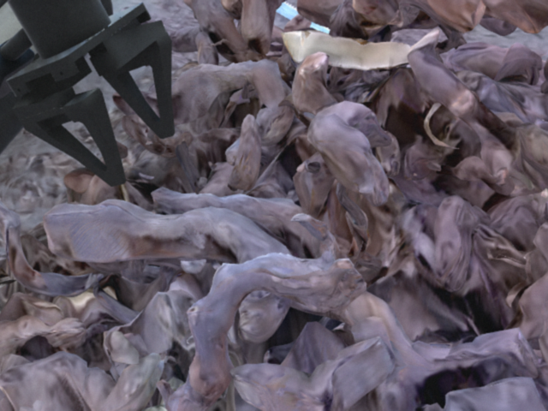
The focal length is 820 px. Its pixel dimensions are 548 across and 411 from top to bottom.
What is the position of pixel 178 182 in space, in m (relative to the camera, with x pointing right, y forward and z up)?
(-0.115, 0.989, 0.027)

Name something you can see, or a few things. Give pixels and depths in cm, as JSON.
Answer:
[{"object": "root", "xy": [246, 159], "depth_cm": 87.0}]

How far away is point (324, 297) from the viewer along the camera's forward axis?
24.46 inches

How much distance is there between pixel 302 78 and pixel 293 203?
0.428 ft

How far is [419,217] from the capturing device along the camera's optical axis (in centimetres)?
77.8

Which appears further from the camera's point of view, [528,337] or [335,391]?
[528,337]

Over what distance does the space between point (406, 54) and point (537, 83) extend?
0.780 ft

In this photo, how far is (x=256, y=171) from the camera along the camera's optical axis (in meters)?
0.878

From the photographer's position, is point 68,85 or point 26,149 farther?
point 26,149

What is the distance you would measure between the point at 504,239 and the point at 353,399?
21.8 centimetres

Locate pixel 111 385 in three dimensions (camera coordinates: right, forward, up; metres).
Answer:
(-0.141, 0.712, -0.157)

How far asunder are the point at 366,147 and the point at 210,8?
0.419 meters

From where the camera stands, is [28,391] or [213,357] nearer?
[213,357]

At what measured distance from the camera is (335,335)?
2.457 ft

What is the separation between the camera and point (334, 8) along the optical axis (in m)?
0.960

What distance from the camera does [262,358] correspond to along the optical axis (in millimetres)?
866

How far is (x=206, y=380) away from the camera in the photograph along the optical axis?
0.651 m

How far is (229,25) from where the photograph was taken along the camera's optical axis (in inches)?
40.83
